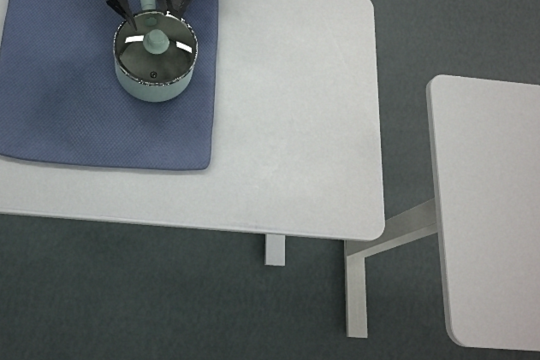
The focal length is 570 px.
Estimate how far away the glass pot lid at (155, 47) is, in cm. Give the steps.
Real size: about 16.8 cm
Edge pixels: (113, 47), (197, 47)
Size in the image = 197 - 113 = 84 px
Depth = focal length * real size / size in the image = 570 * 16.8 / 84 = 114.0 cm
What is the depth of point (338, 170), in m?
1.218
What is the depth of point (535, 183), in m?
1.267
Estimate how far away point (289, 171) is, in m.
1.203
